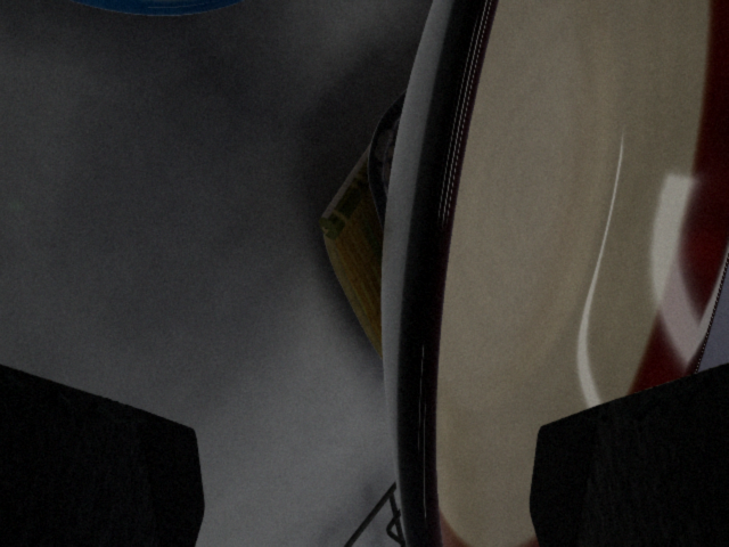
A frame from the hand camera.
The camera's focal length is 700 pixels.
Looking through the camera, point x=393, y=262 is about 0.085 meters away.
Along the depth axis, the black wire dish rack near x=379, y=504 lies beyond point x=26, y=171 by 0.186 meters.
Measured from the camera, point x=75, y=122 is 0.219 meters away.
